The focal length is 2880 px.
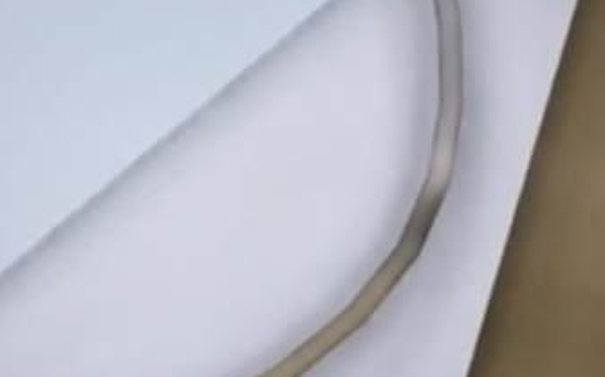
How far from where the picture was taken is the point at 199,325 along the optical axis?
0.35 metres

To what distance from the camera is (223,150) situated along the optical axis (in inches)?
14.21

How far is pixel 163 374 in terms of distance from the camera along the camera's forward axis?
0.34 metres

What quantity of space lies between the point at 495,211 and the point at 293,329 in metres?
0.03

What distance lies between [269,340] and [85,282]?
0.079 ft

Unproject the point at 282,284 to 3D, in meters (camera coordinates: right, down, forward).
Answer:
(-0.002, 0.012, 0.351)

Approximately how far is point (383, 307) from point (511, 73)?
3.8 centimetres

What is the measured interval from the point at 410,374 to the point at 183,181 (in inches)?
1.54

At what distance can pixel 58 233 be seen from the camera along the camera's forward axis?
13.96 inches

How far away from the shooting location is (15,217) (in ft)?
1.15

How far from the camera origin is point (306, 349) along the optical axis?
0.34 meters

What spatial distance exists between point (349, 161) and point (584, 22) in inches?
1.87

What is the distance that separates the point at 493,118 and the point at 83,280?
5.6cm

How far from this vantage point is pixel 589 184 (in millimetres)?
376

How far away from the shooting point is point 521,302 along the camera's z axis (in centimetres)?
36.7

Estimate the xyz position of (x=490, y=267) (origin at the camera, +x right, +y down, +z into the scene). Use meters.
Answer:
(0.023, 0.010, 0.352)

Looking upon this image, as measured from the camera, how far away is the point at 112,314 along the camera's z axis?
0.35 metres

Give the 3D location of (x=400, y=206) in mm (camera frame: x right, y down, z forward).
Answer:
(12, 2, 356)
